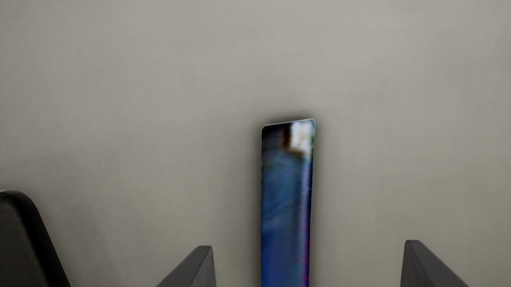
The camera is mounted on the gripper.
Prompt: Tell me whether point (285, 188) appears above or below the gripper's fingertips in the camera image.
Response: Above

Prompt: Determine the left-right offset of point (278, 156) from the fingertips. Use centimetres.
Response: 1.1 cm to the left

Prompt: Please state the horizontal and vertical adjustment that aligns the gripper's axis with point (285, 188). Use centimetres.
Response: 0.8 cm to the left, 4.0 cm down

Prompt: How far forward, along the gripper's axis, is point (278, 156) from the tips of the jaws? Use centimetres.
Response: 8.8 cm

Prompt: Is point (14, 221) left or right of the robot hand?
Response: Left

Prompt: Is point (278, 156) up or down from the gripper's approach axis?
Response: Down

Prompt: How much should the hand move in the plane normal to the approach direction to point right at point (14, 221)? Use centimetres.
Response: 10.1 cm to the left, 3.7 cm down

